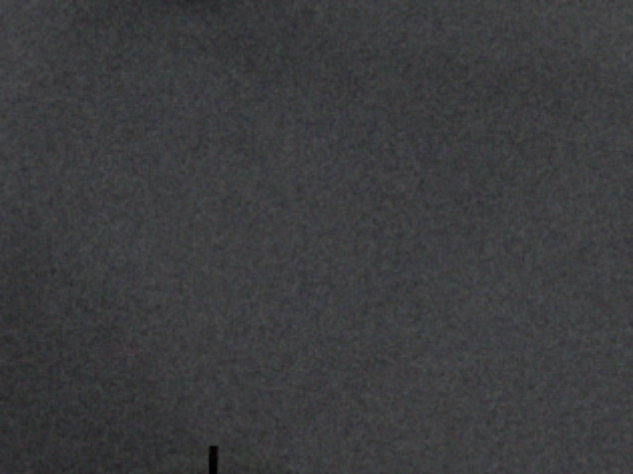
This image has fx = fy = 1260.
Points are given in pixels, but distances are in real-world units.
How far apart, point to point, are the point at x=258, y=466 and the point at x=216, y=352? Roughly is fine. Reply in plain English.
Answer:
The Euclidean distance from the point at x=258, y=466 to the point at x=216, y=352 measures 0.12 m.
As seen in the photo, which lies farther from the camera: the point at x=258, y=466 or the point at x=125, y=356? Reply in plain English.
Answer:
Between the point at x=258, y=466 and the point at x=125, y=356, the one lying at greater depth is the point at x=125, y=356.
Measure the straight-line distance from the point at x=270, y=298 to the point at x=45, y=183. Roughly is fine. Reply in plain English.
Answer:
Straight-line distance, the point at x=270, y=298 to the point at x=45, y=183: 0.05 m.
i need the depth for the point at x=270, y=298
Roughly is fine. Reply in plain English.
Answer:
The range from the camera to the point at x=270, y=298 is 0.25 m.
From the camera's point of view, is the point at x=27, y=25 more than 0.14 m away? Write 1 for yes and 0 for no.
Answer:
1
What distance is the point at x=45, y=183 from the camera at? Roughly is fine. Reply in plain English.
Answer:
The picture puts the point at x=45, y=183 at a depth of 0.25 m.
